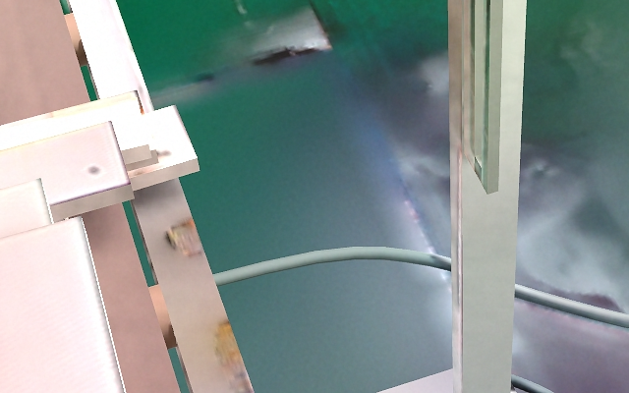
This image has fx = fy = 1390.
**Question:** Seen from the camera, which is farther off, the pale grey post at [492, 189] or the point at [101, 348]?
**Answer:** pale grey post at [492, 189]

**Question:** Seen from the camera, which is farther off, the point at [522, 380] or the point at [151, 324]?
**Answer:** point at [522, 380]

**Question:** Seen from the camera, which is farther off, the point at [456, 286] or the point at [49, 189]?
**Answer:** point at [456, 286]

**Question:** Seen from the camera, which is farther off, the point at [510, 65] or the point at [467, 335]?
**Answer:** point at [467, 335]

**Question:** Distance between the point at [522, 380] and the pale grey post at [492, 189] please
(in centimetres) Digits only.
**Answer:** 73.2

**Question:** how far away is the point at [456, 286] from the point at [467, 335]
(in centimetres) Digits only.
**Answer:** 6.4

